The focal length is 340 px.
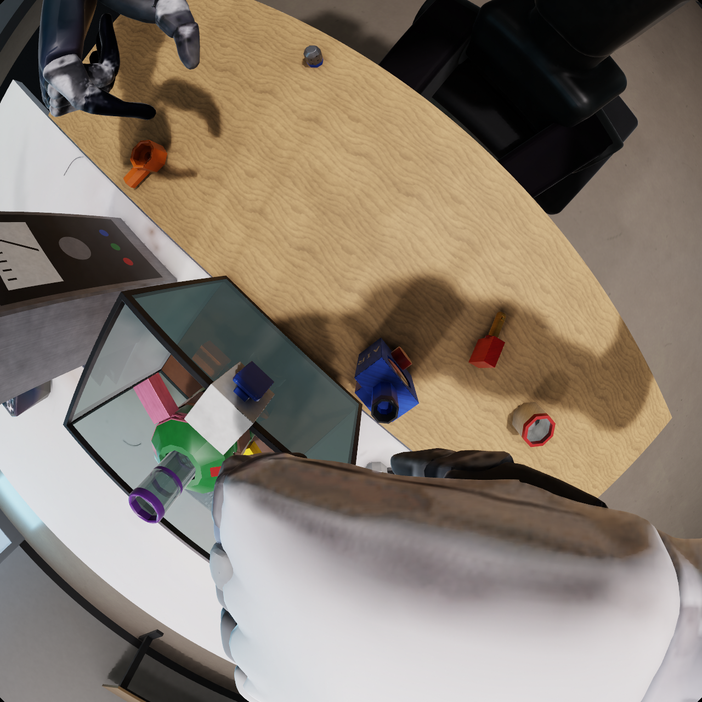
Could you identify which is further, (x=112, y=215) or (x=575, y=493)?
(x=112, y=215)

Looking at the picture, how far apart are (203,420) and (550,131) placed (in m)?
0.603

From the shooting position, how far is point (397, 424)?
13.89 inches

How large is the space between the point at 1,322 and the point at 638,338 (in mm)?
1618

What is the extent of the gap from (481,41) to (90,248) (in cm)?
61.7

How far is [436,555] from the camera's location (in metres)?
0.038

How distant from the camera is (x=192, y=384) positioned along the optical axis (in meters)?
0.352

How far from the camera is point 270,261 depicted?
12.55 inches

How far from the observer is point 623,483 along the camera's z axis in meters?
1.185

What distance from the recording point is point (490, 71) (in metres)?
0.414

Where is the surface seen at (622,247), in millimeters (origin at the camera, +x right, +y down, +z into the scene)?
(1003, -384, 936)

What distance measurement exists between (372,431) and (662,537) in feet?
1.092

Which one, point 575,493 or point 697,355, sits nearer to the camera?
point 575,493

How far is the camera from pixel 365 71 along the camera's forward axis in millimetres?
260

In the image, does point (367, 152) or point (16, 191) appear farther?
point (16, 191)

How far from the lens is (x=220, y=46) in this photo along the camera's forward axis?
0.256 m

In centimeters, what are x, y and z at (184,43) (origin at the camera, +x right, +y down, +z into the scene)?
(-10.1, -18.6, 12.7)
